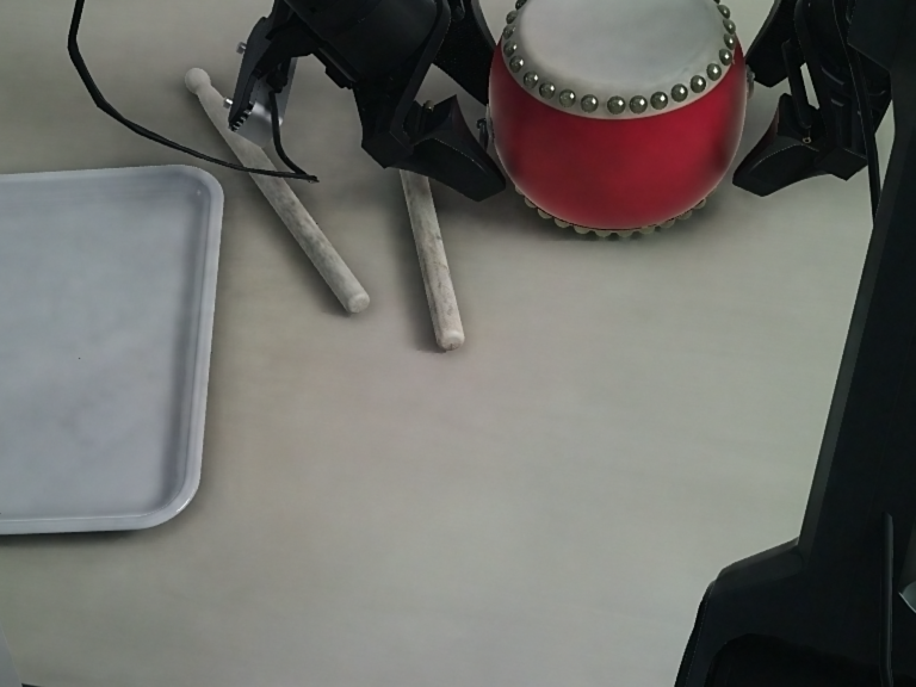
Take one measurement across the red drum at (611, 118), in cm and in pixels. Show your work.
True size ≈ 14.1 cm
Endpoints: (481, 118), (743, 118)
Size in pixels = 743 - 481 = 262 px
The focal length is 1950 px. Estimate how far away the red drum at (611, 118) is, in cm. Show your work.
Depth = focal length * true size / size in pixels = 1950 * 14.1 / 262 = 104.9 cm
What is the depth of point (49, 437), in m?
1.02
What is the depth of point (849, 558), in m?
0.65
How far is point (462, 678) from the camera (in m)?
0.90
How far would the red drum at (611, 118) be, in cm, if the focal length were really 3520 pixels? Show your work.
Depth = focal length * true size / size in pixels = 3520 * 14.1 / 262 = 189.4 cm
